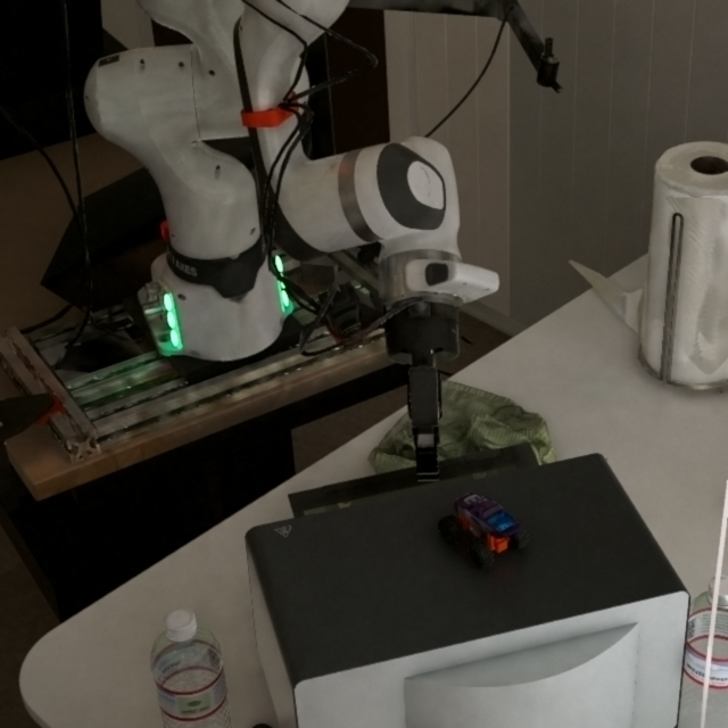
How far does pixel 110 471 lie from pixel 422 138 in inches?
22.63

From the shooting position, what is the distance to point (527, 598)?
1344 mm

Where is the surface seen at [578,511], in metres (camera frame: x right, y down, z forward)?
(0.198, 0.136, 1.432)

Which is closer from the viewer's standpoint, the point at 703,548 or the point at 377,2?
the point at 703,548

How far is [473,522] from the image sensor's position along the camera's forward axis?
138.0cm

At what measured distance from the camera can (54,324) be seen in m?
2.106

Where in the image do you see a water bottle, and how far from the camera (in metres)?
(191, 684), 1.364 metres

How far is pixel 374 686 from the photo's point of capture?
4.296 feet

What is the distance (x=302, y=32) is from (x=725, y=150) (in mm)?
581

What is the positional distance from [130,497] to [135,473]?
72.1 centimetres

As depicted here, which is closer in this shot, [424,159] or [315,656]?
[315,656]

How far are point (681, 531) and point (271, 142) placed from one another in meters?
0.616

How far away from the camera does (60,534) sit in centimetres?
255.3

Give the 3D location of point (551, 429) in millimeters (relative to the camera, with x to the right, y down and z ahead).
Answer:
(224, 78, 1863)

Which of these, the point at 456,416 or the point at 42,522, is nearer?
the point at 456,416

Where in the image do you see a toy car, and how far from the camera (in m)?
(514, 534), 1.381 m

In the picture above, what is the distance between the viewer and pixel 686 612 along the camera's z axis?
4.464 feet

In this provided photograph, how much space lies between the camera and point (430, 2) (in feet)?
7.291

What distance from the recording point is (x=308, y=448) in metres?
3.053
